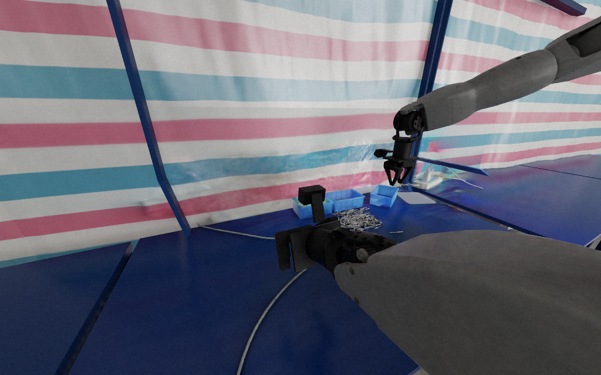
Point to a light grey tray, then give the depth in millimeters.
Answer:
(422, 200), 900 millimeters

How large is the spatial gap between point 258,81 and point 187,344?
0.72 m

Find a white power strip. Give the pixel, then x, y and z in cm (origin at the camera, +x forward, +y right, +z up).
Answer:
(429, 183), at (103.9, 69.2, 2.4)

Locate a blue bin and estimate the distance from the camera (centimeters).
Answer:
(357,203), 82.4 centimeters

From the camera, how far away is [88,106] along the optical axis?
544mm

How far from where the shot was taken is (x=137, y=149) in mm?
616

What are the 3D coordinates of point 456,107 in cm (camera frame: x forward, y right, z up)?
(54.4, 43.8, 22.5)

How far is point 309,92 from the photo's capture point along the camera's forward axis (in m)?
0.75

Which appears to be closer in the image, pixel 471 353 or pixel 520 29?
pixel 471 353

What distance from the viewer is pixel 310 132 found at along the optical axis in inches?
31.10

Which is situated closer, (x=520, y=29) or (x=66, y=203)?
(x=66, y=203)

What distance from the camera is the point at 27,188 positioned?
0.56 meters

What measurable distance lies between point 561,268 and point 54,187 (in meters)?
0.99

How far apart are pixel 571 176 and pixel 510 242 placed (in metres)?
1.98

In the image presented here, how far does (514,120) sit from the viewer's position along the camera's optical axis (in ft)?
4.29

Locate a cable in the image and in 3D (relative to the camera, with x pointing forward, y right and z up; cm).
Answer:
(252, 335), at (35.5, -8.8, -27.2)

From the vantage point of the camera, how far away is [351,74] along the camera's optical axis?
2.625 ft

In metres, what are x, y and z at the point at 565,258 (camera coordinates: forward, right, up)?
(0.104, 0.142, -0.038)

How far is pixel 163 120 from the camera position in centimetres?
61.4

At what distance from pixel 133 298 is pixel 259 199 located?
48.5cm
